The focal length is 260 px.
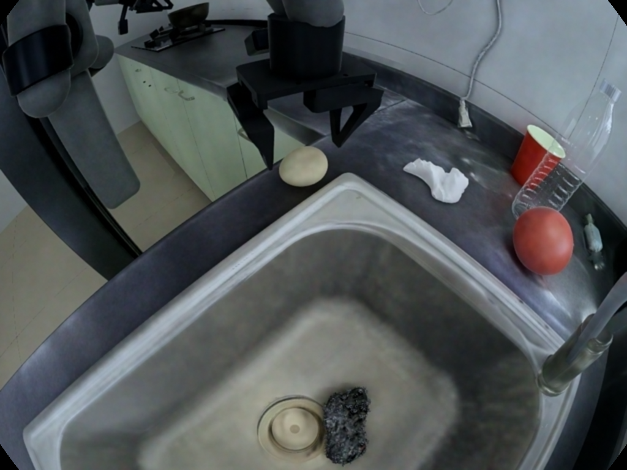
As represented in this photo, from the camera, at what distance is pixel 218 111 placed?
0.58 metres

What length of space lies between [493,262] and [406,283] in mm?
105

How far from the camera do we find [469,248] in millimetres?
249

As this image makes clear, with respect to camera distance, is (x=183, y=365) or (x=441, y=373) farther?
(x=441, y=373)

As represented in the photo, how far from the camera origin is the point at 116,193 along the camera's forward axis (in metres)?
0.40

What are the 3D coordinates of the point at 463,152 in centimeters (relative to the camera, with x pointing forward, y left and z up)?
(35.2, -24.0, 13.1)

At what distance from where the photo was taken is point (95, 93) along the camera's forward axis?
0.27 m

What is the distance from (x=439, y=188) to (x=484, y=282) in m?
0.12

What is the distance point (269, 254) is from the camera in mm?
239

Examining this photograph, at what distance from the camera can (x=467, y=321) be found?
0.22 m

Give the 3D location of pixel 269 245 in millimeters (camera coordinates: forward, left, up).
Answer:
(244, 42, -10)

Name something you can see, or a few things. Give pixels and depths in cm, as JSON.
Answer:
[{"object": "dark grey scourer", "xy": [347, 419], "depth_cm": 25.9}, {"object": "pale egg", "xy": [295, 166], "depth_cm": 25.9}, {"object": "clear plastic bottle", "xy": [572, 170], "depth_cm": 17.5}, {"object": "wok", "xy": [182, 18], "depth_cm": 78.1}, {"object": "crumpled white tissue", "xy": [454, 186], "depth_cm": 27.5}, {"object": "red tomato", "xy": [539, 253], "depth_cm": 19.5}]

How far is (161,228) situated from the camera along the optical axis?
1211 mm

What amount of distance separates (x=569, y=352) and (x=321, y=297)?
30.8 cm

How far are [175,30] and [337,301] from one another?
1355mm

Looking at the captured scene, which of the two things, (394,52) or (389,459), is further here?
(394,52)

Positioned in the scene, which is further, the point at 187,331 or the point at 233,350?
the point at 233,350

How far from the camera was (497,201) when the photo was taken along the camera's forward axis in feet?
0.96
